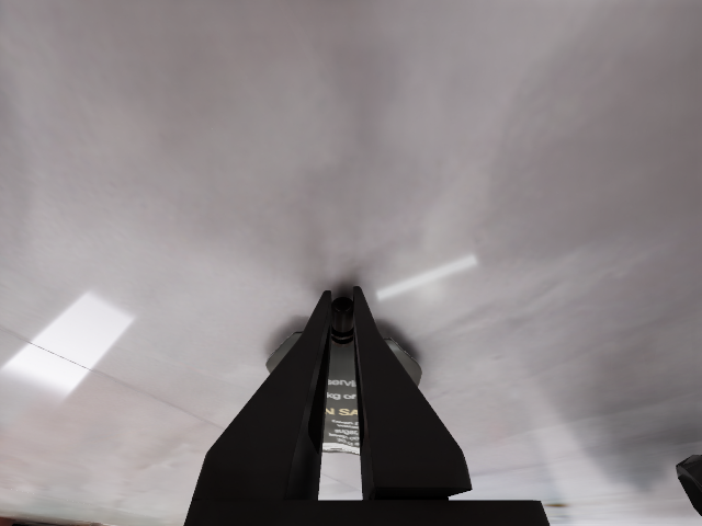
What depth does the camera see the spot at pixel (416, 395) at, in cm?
6.7 centimeters
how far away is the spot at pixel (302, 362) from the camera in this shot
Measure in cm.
8.1 centimeters
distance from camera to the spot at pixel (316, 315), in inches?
4.1 inches
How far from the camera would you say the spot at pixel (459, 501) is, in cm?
5.1 centimeters
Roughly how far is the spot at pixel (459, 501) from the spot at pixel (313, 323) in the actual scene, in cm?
6.3 centimeters
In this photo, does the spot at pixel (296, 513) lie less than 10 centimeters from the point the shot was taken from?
yes
